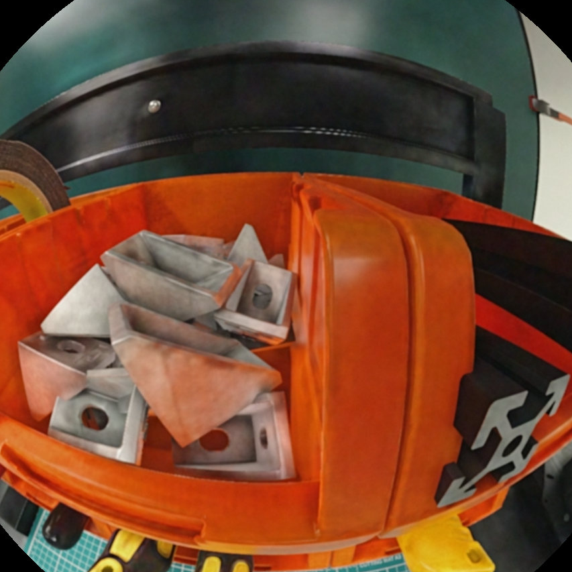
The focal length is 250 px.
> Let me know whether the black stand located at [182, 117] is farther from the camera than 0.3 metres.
No
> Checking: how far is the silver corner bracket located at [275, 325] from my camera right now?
0.064 metres
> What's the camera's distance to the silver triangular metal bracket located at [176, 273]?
0.078 metres
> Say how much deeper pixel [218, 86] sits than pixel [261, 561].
0.062 metres
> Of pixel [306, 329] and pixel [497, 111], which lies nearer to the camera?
Pixel [306, 329]
